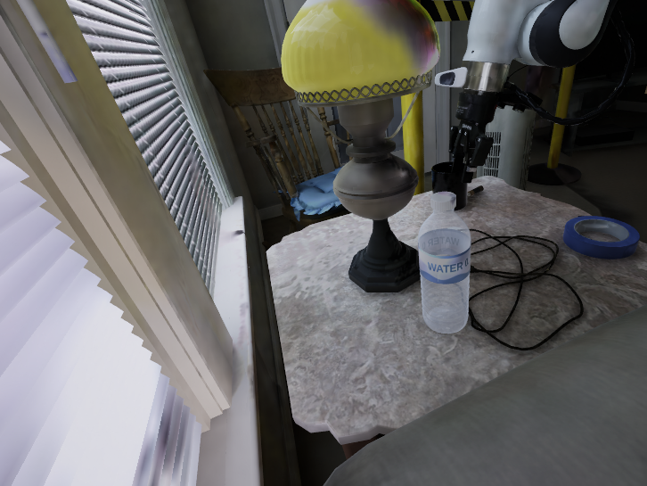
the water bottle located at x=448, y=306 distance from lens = 39 cm
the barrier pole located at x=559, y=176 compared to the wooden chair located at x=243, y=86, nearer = the wooden chair
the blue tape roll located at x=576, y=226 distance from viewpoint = 53 cm
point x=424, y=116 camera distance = 214 cm
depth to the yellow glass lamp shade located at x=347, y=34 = 32 cm
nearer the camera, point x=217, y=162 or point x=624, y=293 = point x=624, y=293
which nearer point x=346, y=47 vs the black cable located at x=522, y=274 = point x=346, y=47
